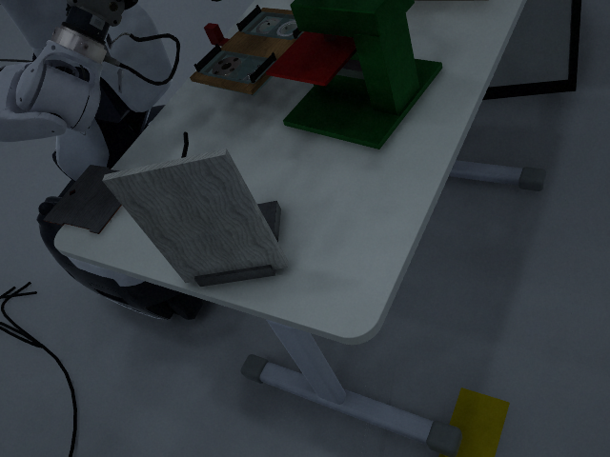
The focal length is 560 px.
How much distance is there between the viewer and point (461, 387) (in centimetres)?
126.7

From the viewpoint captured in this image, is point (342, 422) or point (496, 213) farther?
point (496, 213)

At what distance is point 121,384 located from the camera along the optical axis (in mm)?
1576

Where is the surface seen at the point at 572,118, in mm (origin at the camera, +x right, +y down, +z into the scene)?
(786, -324, 1660)

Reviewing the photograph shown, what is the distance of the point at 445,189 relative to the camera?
164.3 cm

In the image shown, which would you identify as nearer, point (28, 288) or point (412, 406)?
point (412, 406)

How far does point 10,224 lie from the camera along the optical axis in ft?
7.36

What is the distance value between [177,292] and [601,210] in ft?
3.66

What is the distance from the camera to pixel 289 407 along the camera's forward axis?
1.37 metres

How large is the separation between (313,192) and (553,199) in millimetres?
937

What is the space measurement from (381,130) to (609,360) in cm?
77.0

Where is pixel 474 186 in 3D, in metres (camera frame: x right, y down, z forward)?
(0.485, -0.122, 1.619)

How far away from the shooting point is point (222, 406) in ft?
4.70

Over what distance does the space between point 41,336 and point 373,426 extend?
44.17 inches

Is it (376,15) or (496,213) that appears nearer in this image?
(376,15)

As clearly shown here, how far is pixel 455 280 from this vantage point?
4.743 feet

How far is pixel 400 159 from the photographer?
32.27 inches
